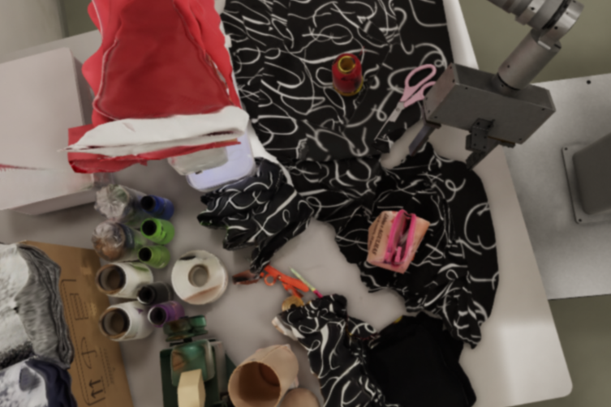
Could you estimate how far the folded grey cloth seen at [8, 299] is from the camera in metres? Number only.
1.04
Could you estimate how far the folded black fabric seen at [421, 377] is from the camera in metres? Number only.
1.27
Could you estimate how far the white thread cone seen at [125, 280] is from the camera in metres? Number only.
1.26
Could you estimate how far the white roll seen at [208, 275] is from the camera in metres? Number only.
1.36
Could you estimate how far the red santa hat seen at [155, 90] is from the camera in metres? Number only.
1.16
